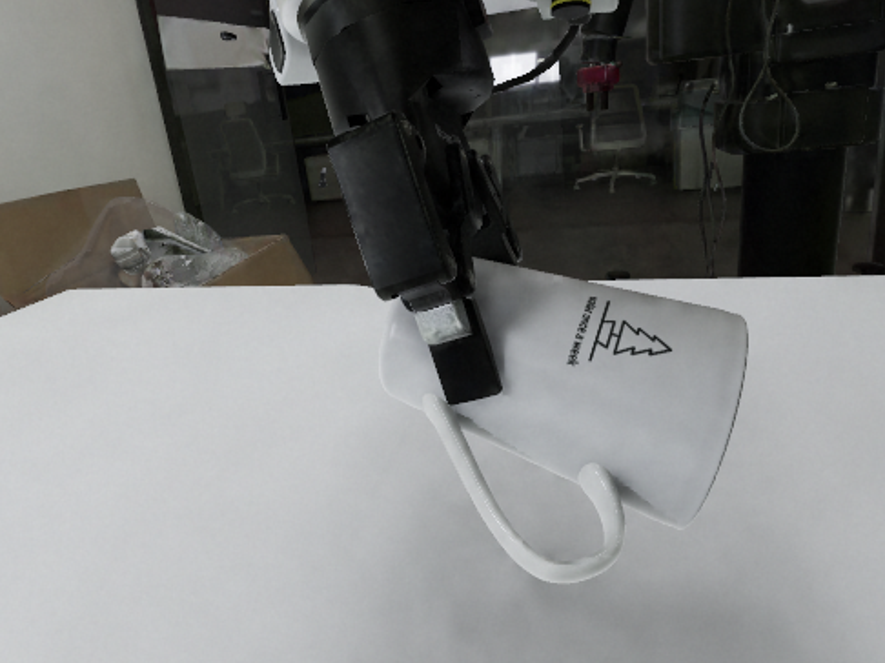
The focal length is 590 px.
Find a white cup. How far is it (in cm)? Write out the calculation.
Pixel: (579, 414)
Edges: (390, 393), (721, 463)
Apparent size = sqrt((721 - 390)^2 + (463 - 393)^2) = 338 px
Actual size ≈ 12.4 cm
Distance = focal length * actual size / apparent size = 590 * 12.4 / 338 = 21.6 cm
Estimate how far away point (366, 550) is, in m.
0.30
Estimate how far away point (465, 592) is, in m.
0.27
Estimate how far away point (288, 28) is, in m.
0.26
